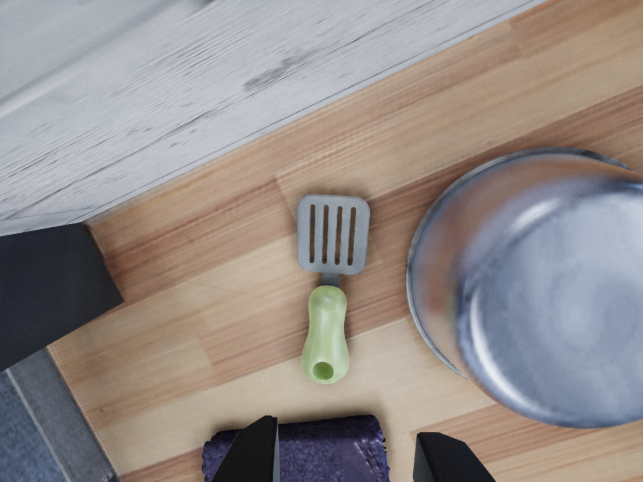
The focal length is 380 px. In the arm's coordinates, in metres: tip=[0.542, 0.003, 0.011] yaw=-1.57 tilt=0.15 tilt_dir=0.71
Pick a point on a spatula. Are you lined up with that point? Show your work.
Spatula: at (326, 320)
Going straight down, the gripper lands at: (351, 343)
Error right in the picture ≈ -0.011 m
Error up in the picture ≈ 0.020 m
Picture right, in the arm's axes = (cos(yaw), sin(yaw)) = (cos(-1.57), sin(-1.57)) = (0.001, -1.000)
Picture up, in the arm's axes = (-sin(yaw), cos(yaw)) = (1.000, 0.001)
Move = error right * picture right + error up * picture up = -0.011 * (0.001, -1.000) + 0.020 * (1.000, 0.001) = (0.020, 0.011) m
New position = tip + move = (0.542, 0.003) + (0.020, 0.011) = (0.562, 0.014) m
Distance to move = sqrt(0.020^2 + 0.011^2) = 0.023 m
Lined up (within 0.02 m)? 0.023 >= 0.02, so no
